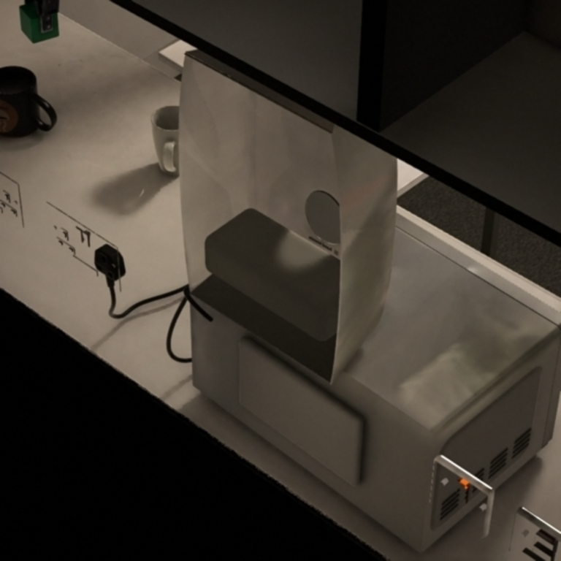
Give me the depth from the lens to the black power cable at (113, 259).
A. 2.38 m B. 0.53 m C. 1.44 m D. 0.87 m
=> A. 2.38 m
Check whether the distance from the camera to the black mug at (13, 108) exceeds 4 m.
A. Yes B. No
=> B. No
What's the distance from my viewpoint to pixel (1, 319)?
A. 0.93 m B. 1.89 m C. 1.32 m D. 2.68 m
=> D. 2.68 m
